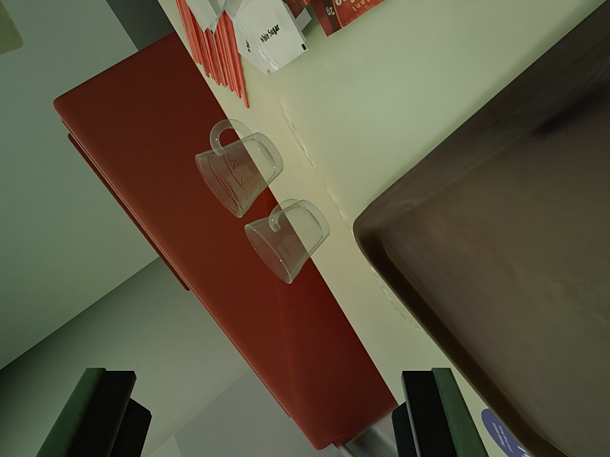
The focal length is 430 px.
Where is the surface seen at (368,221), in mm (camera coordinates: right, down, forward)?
(54, -6, 364)

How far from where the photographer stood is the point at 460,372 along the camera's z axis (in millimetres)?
407

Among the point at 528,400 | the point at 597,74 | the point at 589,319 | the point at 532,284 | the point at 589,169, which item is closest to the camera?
the point at 597,74

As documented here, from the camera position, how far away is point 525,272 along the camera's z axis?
27.4 cm

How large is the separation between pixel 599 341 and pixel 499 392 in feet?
0.527

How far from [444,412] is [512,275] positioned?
0.711 ft

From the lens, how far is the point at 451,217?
29.9 centimetres

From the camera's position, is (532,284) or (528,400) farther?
(528,400)

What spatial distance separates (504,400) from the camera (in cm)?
39.6

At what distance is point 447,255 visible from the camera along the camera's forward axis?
1.092 ft

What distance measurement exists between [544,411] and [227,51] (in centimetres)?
43.1

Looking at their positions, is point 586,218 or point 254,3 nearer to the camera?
point 586,218

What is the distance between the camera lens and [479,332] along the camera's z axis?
369mm

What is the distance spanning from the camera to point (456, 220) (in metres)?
0.296

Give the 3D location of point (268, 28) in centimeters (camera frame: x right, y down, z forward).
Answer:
(-2.3, -12.7, 27.1)

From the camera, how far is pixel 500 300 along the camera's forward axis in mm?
314

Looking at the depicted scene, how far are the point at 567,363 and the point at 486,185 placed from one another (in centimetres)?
14.8
